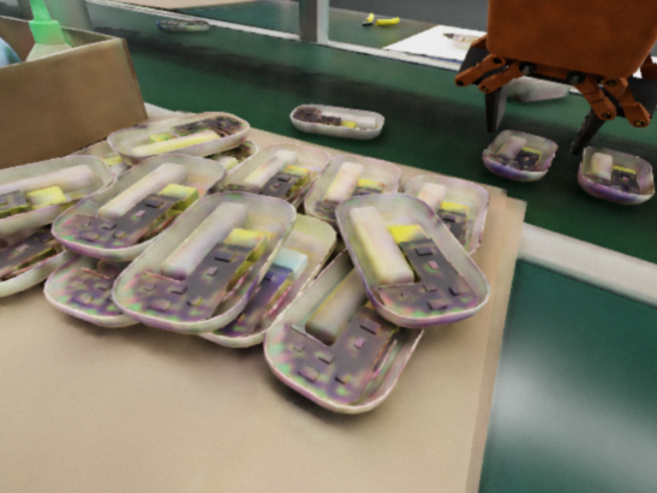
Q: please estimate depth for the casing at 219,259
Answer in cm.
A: 15.5 centimetres
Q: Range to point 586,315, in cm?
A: 17.9 centimetres
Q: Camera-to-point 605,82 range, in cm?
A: 21.5 centimetres
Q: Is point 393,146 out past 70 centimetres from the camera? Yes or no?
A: no
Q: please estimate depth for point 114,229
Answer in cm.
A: 17.1 centimetres
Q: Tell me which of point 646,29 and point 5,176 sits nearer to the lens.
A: point 646,29
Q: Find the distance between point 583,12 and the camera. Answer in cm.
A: 17.7 centimetres
